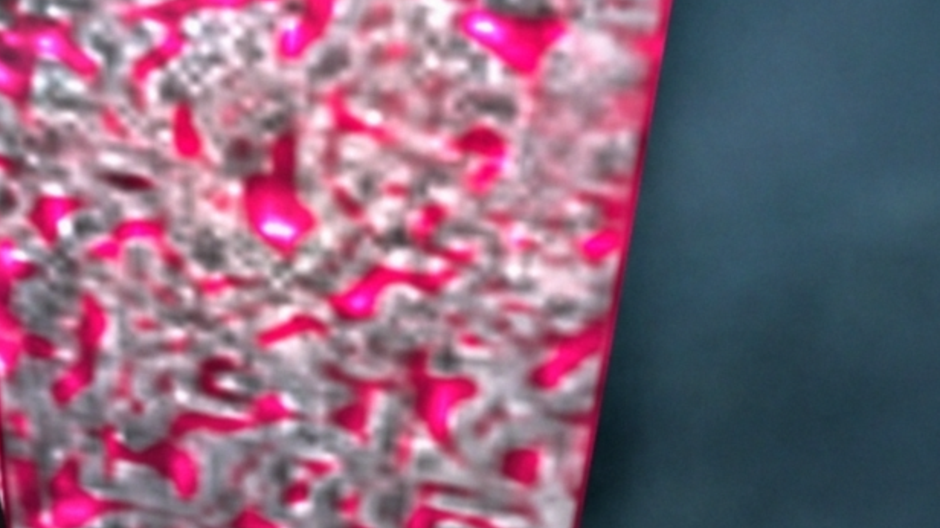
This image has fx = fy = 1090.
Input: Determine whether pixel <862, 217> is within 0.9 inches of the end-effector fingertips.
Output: no
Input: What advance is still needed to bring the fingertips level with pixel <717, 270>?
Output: 1.2 inches ahead.
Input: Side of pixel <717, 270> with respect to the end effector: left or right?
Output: I'm going with right.
